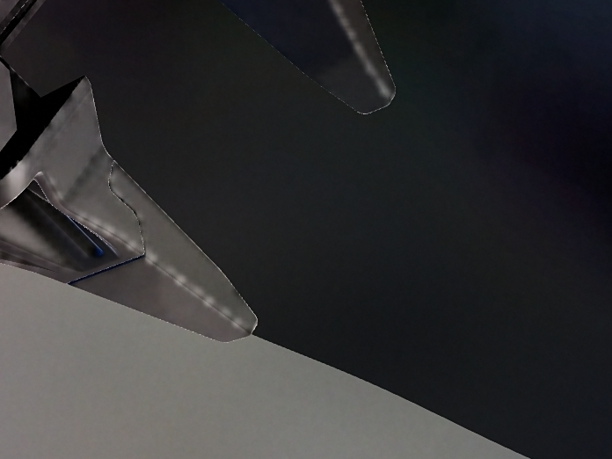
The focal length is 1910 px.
Pixel (18, 143) closer than pixel (352, 21)? yes
Now find how far pixel (48, 134) is from pixel (14, 13). Tell me briefly. The 3D distance between pixel (14, 13) and pixel (48, 134) comes to 0.043 m.
I want to know how far pixel (48, 134) is from the camera. Tell me briefly. Pixel (48, 134) is at a depth of 0.345 m.
Find the distance between pixel (94, 134) and the camera. Use a full sentence. In this image, the depth of pixel (94, 134) is roughly 0.363 m.
Quick check: how far is pixel (18, 143) from pixel (219, 283)? Use a full sentence. Measured in 3D, the distance from pixel (18, 143) to pixel (219, 283) is 0.061 m.
Need depth of pixel (219, 283) from the camera. Tell me briefly. The scene depth at pixel (219, 283) is 0.391 m.
Work out how far pixel (14, 13) is from the camera's viewpoint. Tell me briefly. The camera sees pixel (14, 13) at a depth of 0.377 m.
